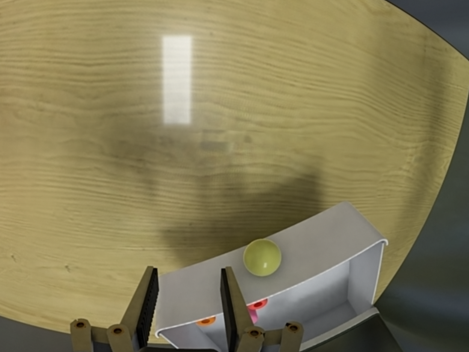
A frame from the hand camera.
How much should the hand move up or down, in its own frame, to line up with point (327, 223)? It's 28 mm up.
Which way, and how far, should the hand shift sideways to be centered on point (351, 259)? That's 176 mm to the right.
Tell me if point (327, 223) is further right than the fingers. (yes/no) yes
Along the approach axis only, how far from the fingertips to point (351, 259)? I'd say 57 mm.
